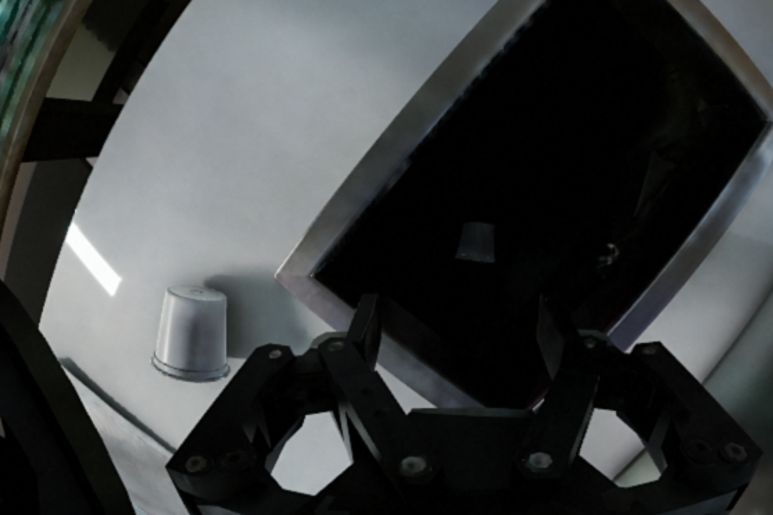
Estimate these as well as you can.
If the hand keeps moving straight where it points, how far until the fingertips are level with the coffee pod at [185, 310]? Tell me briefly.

Still 0.015 m.

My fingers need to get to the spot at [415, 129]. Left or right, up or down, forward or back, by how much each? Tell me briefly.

0.020 m to the left, 0.070 m up and 0.060 m forward.

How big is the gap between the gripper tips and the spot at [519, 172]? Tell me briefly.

Something like 0.364 m.

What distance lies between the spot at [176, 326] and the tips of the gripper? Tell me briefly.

0.150 m in a straight line.

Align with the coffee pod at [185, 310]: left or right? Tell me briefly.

Hmm, left.

